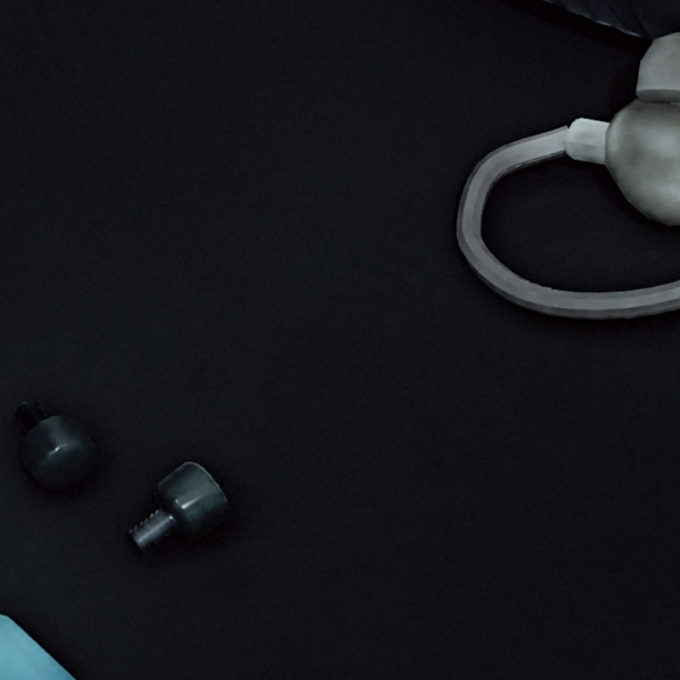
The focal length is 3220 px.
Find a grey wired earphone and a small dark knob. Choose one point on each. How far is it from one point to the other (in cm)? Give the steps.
Grey wired earphone: pixel (666, 165), depth ≈ 40.4 cm
Small dark knob: pixel (181, 505), depth ≈ 38.4 cm
Offset across the image ≈ 7.1 cm
Depth offset = 40.4 - 38.4 = 2.0 cm
Total distance = sqrt(offset across the image^2 + depth offset^2) = sqrt(7.1^2 + 2.0^2) = 7.4 cm
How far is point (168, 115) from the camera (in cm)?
44.2
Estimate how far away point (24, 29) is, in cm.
45.8
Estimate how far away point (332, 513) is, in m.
0.391
